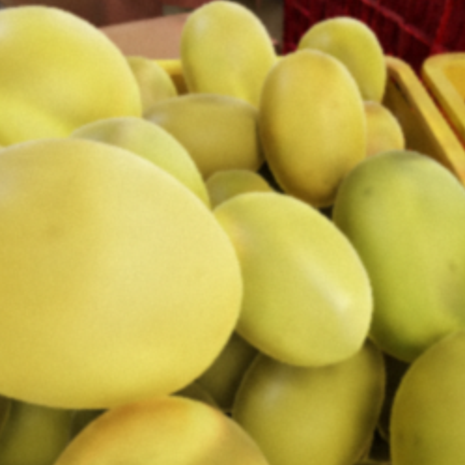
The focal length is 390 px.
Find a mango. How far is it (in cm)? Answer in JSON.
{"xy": [55, 286], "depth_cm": 7.3}
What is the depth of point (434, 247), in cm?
14.1
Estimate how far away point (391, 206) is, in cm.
15.2
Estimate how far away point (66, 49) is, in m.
0.149
